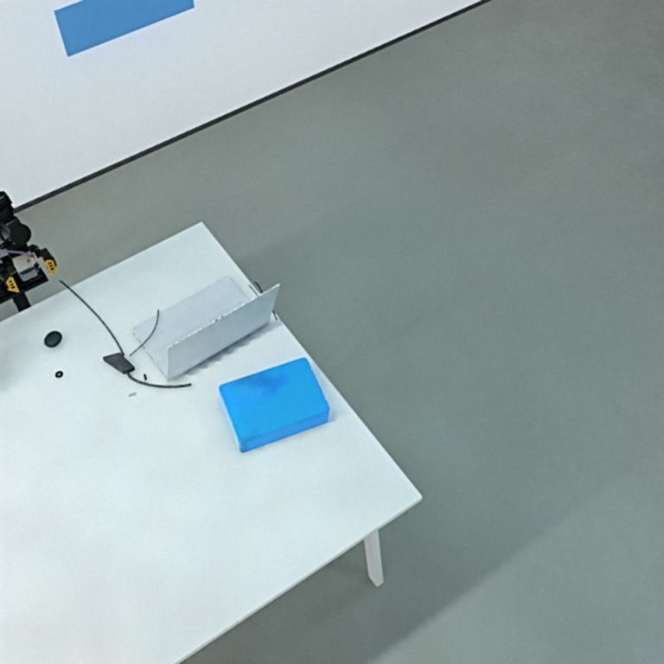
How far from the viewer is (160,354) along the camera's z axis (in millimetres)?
2538

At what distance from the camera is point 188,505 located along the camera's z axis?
228.2cm

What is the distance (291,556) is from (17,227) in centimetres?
112.4

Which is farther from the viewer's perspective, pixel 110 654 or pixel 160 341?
pixel 160 341

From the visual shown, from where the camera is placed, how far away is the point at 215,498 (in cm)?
229.4

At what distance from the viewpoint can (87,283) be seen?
8.856 feet

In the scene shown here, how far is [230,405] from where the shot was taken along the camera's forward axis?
2.37 metres

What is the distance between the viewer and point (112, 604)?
2129 mm

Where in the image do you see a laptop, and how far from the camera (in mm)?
(205,330), 2316 mm

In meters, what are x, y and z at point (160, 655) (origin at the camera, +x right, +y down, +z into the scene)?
(-0.428, 0.807, 2.062)

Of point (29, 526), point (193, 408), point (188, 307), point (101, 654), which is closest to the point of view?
point (101, 654)

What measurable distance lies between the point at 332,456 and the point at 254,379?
0.32m

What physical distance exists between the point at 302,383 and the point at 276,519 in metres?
0.40

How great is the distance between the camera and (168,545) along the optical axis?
2217mm

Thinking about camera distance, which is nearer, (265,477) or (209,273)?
(265,477)

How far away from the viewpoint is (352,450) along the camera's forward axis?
2.38 meters

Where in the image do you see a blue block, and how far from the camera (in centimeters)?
(268,409), 236.4 centimeters

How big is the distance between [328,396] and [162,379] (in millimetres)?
508

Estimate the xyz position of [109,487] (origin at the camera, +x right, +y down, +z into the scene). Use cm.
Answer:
(-62.1, 43.3, 230.8)
